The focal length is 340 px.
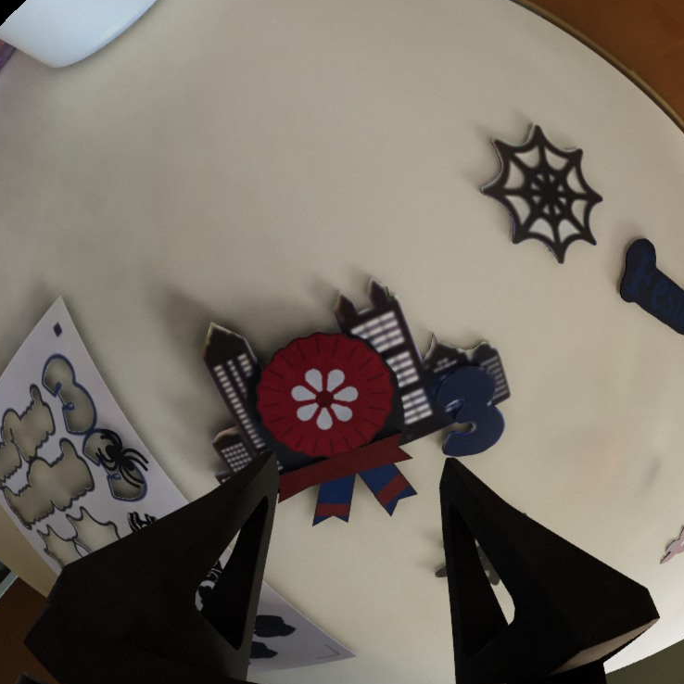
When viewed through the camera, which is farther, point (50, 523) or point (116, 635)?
point (50, 523)

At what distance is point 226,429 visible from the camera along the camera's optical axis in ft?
0.447

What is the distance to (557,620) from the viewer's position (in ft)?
0.100

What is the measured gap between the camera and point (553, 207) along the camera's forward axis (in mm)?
118

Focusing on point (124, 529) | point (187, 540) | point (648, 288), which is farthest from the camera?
point (124, 529)

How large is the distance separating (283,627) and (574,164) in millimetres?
308

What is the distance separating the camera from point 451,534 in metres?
0.085

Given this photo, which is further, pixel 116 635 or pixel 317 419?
pixel 317 419

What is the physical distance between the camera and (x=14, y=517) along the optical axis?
160 millimetres

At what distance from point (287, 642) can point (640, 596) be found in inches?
9.40

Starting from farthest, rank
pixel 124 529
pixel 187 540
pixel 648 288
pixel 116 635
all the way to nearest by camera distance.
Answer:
pixel 124 529 → pixel 648 288 → pixel 187 540 → pixel 116 635

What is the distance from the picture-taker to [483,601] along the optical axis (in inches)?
2.72

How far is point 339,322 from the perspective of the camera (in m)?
0.129

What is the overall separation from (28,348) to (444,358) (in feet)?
0.701

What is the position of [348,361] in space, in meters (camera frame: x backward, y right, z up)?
(-0.130, 0.003, -0.007)

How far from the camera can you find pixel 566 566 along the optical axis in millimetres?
41

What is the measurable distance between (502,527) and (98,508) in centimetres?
21.1

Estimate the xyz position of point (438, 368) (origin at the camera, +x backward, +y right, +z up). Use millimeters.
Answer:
(-132, 39, -10)

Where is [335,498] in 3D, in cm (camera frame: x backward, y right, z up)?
(-14.2, -0.3, -7.0)

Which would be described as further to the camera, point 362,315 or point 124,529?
point 124,529

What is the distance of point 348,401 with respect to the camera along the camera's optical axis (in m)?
0.134

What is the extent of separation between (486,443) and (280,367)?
95mm

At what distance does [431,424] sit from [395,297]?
55mm
